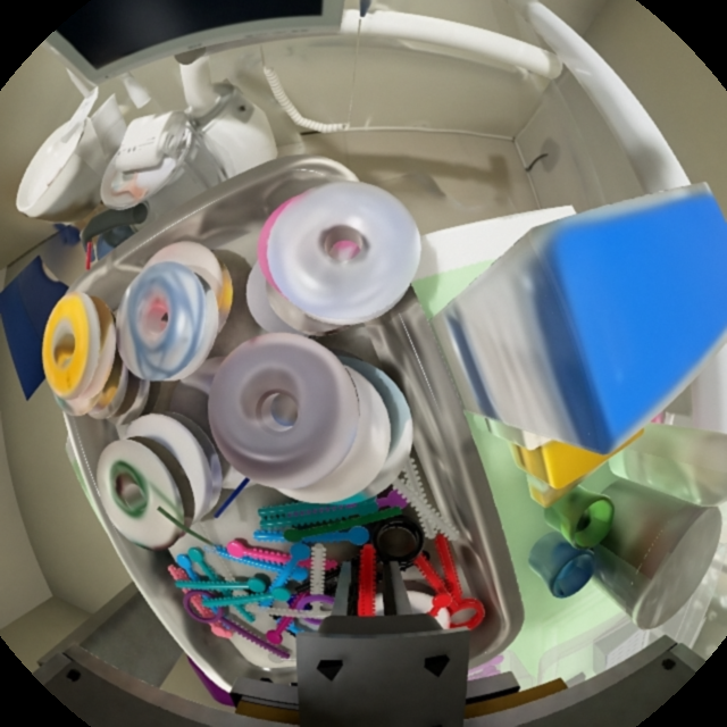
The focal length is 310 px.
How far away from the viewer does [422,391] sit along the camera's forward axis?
132mm

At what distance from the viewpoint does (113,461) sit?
4.37 inches

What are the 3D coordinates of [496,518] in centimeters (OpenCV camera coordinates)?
(6.1, 7.1, 12.3)

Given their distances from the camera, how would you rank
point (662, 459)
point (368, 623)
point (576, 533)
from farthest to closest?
point (576, 533)
point (662, 459)
point (368, 623)

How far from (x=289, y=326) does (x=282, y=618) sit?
165mm

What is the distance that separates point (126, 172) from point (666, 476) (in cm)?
83.0

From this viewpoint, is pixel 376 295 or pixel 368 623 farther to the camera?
pixel 376 295

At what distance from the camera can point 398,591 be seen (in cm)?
10.2

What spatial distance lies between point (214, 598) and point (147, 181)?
65.6 cm

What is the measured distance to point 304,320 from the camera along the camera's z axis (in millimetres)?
126

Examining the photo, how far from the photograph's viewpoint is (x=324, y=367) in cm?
10.1

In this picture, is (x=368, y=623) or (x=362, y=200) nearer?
(x=368, y=623)

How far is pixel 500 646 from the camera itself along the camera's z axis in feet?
0.39

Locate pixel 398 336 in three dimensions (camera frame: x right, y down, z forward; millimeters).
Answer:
(15, -12, 134)

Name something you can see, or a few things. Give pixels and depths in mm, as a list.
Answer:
- blue topped box [629,276]: 45 mm
- elastic chain spool [325,418]: 100 mm
- green hollow cylinder [582,511]: 114 mm

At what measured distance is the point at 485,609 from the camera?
14.0 centimetres

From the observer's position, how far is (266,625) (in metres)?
0.14

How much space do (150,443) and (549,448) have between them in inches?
7.01
